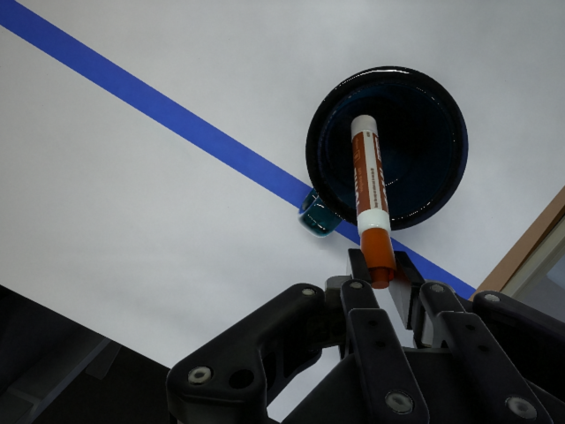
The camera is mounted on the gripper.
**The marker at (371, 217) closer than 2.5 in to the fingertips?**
Yes

